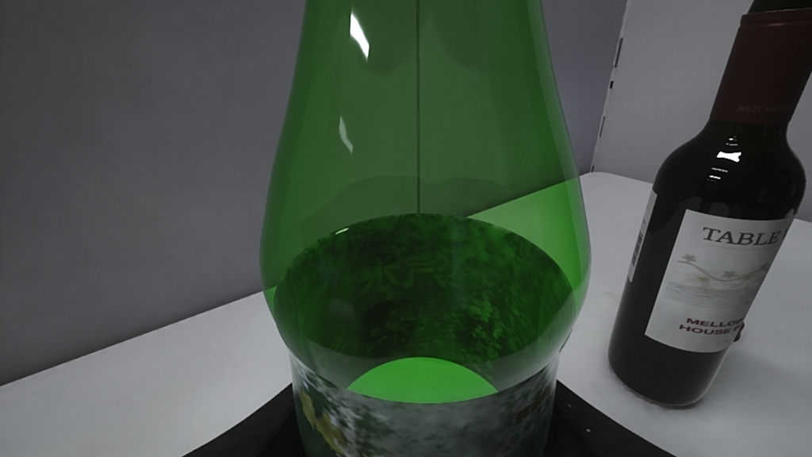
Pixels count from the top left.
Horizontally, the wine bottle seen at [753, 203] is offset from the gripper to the right.
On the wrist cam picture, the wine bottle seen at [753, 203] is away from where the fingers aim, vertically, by 2.1 inches up.
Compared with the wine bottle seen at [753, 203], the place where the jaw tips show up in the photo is lower.
